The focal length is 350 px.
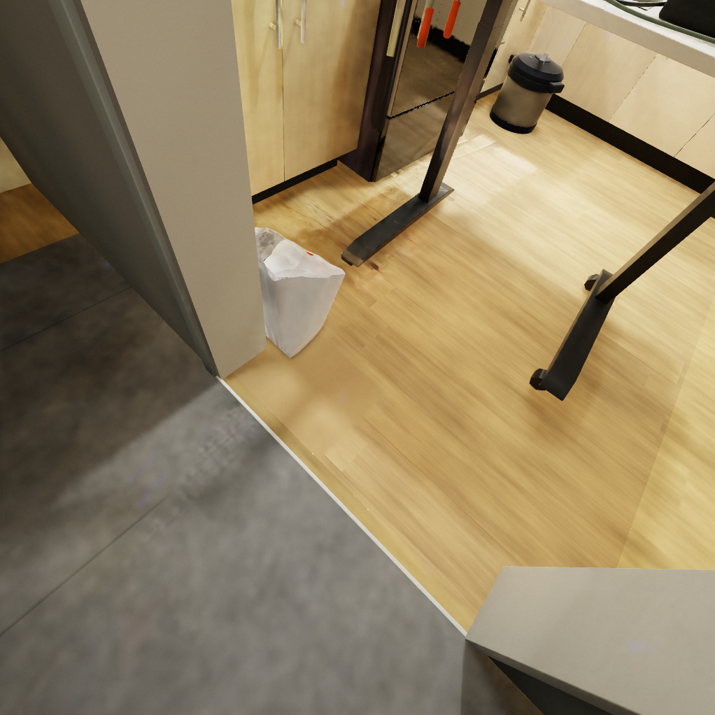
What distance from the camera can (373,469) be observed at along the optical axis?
91.1 cm

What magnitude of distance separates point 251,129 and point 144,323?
66.1 cm

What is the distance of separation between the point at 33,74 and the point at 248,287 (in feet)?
1.46

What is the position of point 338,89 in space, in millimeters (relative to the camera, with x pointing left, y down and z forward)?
(65, -921, 1185)

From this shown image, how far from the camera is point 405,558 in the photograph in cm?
81.9

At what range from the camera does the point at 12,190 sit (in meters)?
1.19

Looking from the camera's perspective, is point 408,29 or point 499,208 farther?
point 499,208

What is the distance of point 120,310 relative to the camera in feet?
3.34

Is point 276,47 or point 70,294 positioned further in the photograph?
point 70,294

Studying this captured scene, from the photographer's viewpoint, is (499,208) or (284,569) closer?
(284,569)

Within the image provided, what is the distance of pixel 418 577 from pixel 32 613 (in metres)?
0.78

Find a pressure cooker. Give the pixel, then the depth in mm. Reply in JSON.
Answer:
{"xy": [531, 68], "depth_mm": 1797}

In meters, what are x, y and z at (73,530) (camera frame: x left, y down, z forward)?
(0.604, 0.368, 0.737)

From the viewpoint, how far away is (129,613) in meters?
0.69

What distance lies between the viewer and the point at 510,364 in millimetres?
1163

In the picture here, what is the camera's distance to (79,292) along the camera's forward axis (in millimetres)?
1027

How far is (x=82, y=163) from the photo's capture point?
0.62 meters

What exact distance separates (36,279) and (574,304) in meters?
1.84
